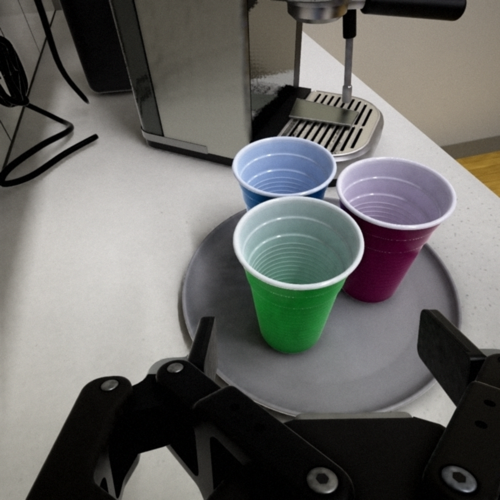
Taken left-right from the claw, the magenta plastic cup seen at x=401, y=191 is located 10.5cm to the right.
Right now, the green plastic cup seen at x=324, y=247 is 14.3cm from the gripper tips.
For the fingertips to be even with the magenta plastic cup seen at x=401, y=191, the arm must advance 18.6cm.
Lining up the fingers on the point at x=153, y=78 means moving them 16.1cm to the left and 15.3cm up.
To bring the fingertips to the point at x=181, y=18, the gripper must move 11.0cm to the left, 20.7cm up and 31.6cm forward.
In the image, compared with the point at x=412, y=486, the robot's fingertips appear higher.
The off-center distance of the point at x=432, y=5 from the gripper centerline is 17.3cm to the right.
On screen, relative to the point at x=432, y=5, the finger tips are lower.
